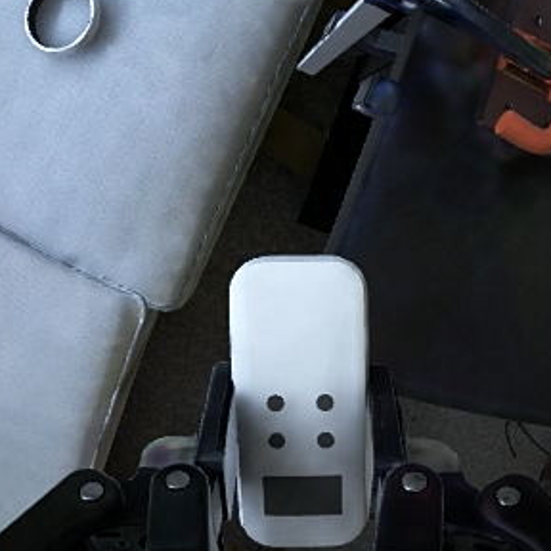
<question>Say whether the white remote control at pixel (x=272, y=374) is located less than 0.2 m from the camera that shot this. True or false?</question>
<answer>true</answer>
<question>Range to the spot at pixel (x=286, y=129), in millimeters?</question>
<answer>920 mm</answer>
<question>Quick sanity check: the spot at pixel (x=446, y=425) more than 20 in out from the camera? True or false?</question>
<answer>true</answer>
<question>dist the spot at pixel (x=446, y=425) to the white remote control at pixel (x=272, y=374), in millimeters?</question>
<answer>1133 mm</answer>
